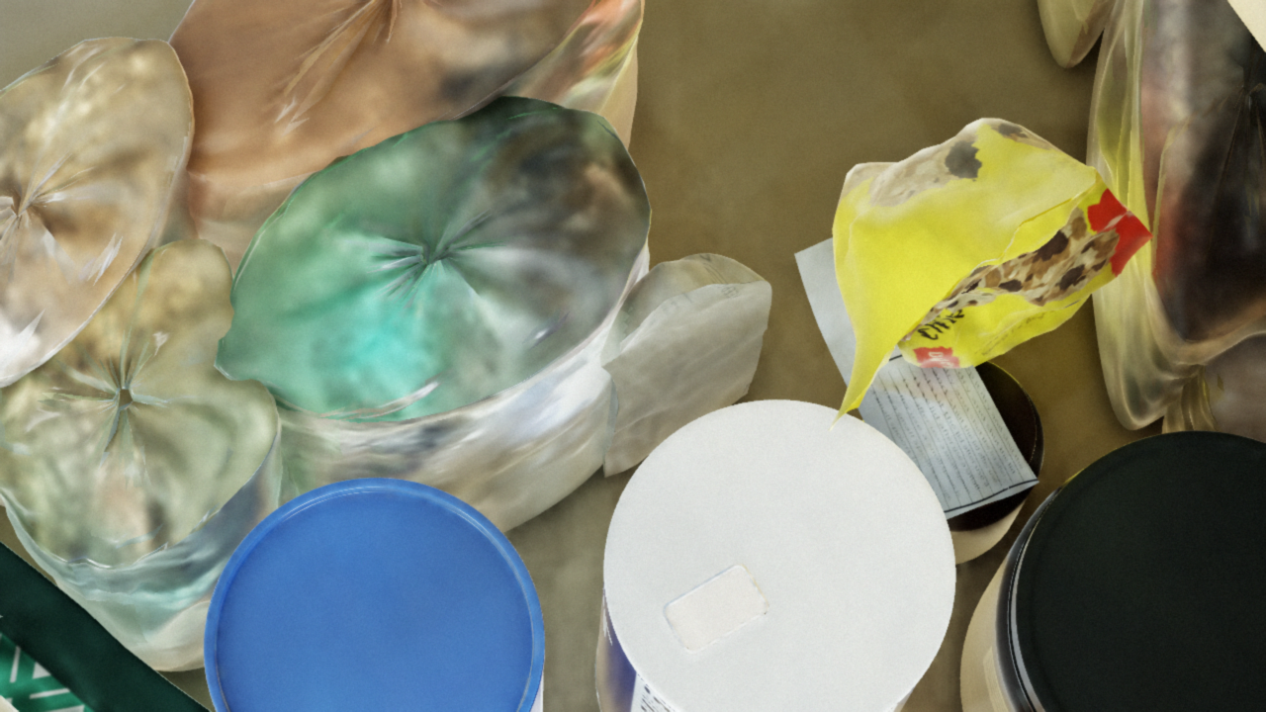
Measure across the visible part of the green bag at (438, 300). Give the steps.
Actual size ~ 8.7 cm
Endpoints: (242, 257), (607, 337)
Size in the image = sqrt((607 - 242)**2 + (337 - 257)**2) = 374 px
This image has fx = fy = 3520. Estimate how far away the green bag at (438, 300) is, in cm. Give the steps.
Distance = focal length * actual size / size in the image = 3520 * 8.7 / 374 = 81.9 cm
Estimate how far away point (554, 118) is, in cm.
82.9
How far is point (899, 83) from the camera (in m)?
1.008
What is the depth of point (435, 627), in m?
0.765
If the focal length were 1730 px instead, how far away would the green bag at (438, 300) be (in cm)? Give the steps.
Distance = focal length * actual size / size in the image = 1730 * 8.7 / 374 = 40.2 cm
